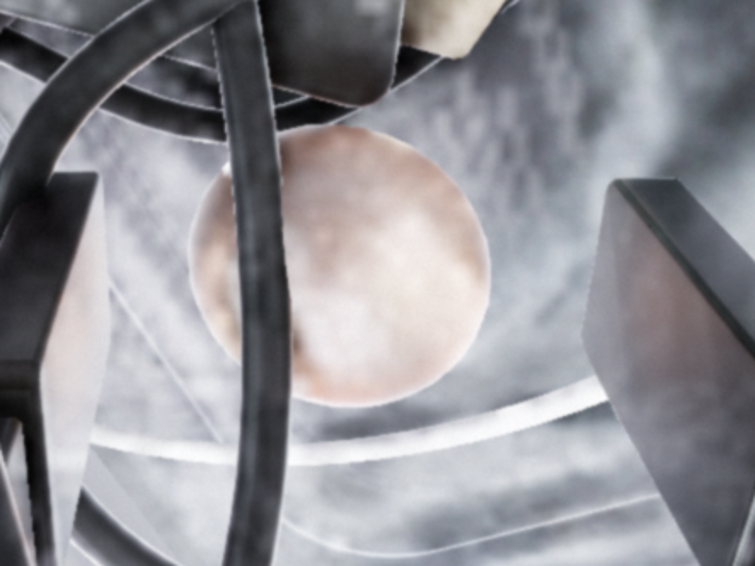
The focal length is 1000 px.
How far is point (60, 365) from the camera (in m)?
0.080
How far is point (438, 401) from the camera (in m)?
0.163
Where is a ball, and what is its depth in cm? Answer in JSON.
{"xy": [375, 231], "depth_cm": 9.8}
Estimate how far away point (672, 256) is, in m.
0.088
